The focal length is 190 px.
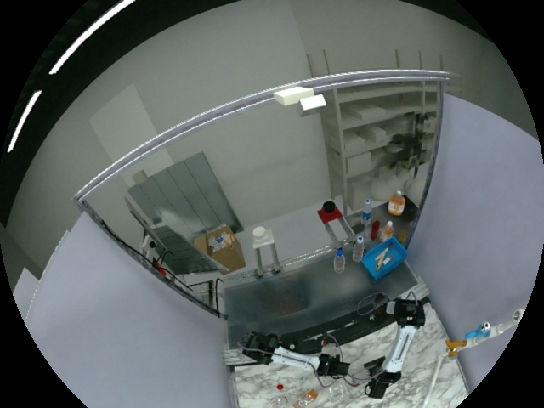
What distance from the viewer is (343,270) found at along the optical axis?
101.2cm

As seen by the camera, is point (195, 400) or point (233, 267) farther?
point (233, 267)

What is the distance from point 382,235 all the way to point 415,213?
1.333ft

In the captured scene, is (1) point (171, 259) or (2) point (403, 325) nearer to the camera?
(2) point (403, 325)

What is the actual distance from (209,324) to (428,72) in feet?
4.635

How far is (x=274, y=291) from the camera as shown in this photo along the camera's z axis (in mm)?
1039

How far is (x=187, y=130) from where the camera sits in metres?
0.350

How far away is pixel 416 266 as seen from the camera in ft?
2.744

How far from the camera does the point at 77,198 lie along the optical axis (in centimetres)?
35.8

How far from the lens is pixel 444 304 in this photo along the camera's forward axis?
58.4 centimetres

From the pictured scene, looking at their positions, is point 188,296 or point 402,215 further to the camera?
point 402,215

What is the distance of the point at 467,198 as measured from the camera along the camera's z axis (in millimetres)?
419

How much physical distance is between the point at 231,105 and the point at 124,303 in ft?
2.148

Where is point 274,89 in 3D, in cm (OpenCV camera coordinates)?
(0.6, -22.5, 32.7)

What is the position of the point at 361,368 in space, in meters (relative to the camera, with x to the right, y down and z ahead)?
(0.420, 0.770, 0.576)

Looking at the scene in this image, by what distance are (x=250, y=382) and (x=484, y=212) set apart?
4.065ft

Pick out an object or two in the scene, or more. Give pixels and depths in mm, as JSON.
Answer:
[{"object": "blue parts bin", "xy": [397, 251], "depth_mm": 930}, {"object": "large clear bottle", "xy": [337, 393], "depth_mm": 511}, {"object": "orange bottle", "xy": [398, 199], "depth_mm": 1086}]

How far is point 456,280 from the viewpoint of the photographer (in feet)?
1.669
